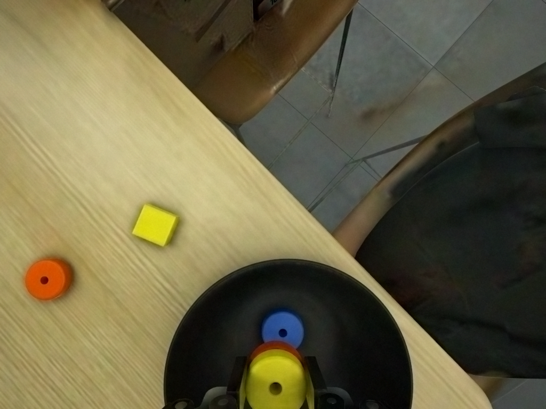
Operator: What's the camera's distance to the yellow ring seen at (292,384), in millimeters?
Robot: Around 155 mm
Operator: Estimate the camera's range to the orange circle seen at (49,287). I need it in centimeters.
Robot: Around 23.9 cm
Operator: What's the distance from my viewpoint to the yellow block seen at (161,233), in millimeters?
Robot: Around 240 mm
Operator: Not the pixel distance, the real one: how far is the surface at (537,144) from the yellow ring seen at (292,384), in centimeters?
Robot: Around 39.7 cm
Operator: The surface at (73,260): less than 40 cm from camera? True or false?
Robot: True
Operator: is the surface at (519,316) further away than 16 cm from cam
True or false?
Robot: True
